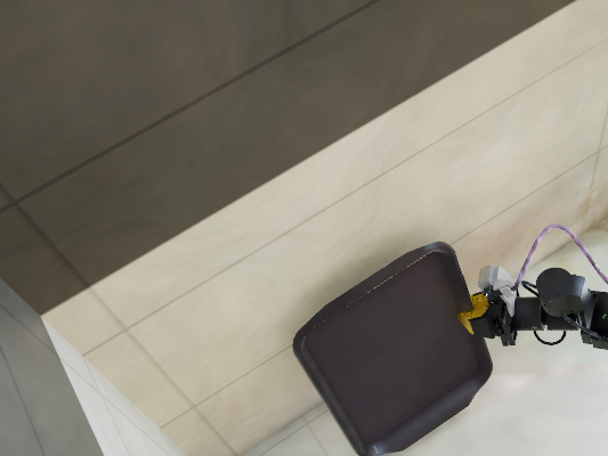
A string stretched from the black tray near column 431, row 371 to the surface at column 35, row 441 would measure 0.89 meters.
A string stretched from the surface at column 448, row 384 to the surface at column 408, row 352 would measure 0.15 meters.
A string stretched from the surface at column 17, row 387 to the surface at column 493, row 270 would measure 0.82 meters.
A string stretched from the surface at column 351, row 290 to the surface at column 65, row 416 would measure 0.52 meters.
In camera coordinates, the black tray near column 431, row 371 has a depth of 1.40 meters.
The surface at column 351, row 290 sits 1.18 meters from the camera.
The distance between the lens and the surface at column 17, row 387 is 0.67 meters.
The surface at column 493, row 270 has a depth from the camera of 1.27 meters.
